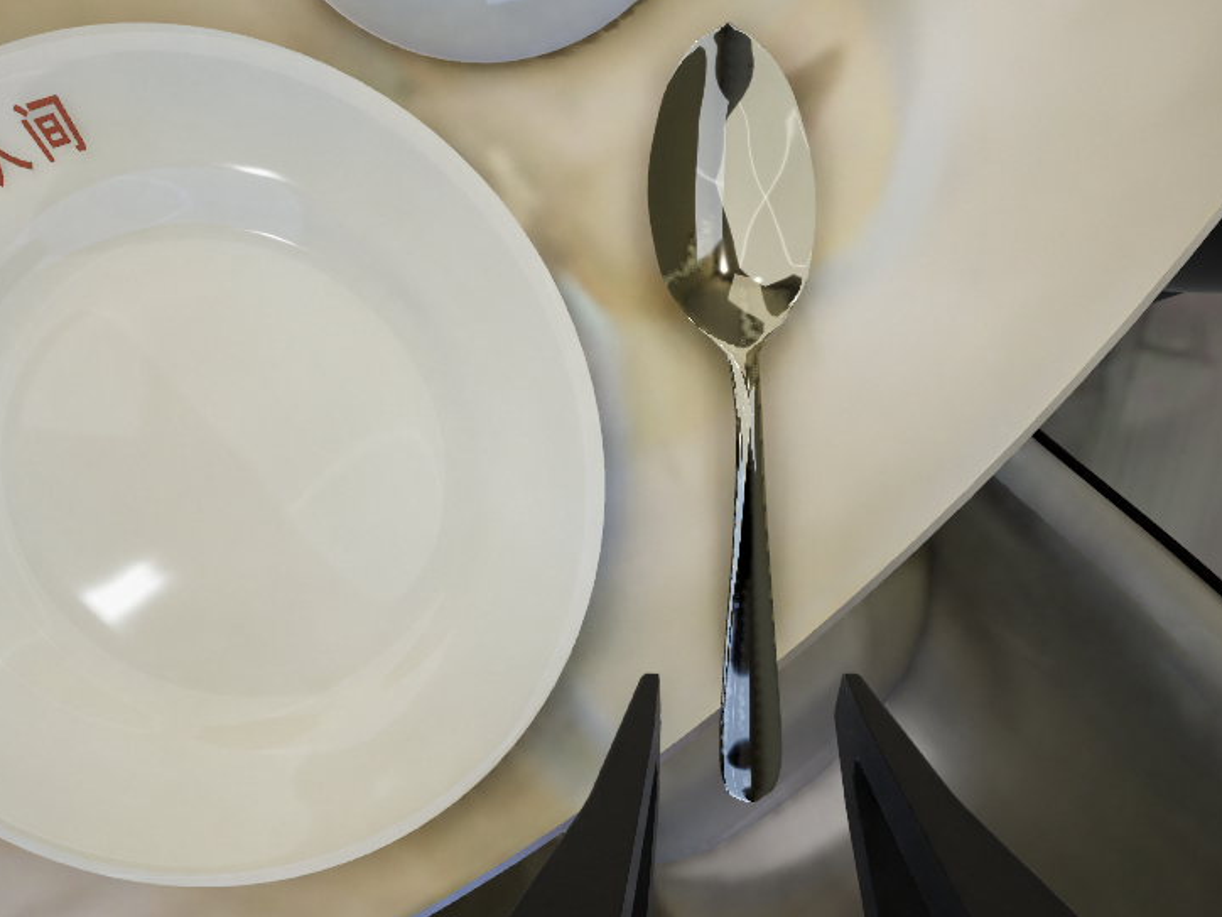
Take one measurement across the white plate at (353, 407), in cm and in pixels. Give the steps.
Real size ~ 20.3 cm
Edge pixels: (215, 28), (215, 886)
Size in the image = 886 - 28 = 858 px
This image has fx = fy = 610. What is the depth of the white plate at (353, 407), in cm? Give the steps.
Depth = focal length * real size / size in the image = 610 * 20.3 / 858 = 14.4 cm
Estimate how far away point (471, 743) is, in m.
0.15
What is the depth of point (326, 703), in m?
0.16
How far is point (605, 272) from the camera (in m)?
0.16
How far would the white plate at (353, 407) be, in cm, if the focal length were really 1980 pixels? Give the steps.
Depth = focal length * real size / size in the image = 1980 * 20.3 / 858 = 46.8 cm
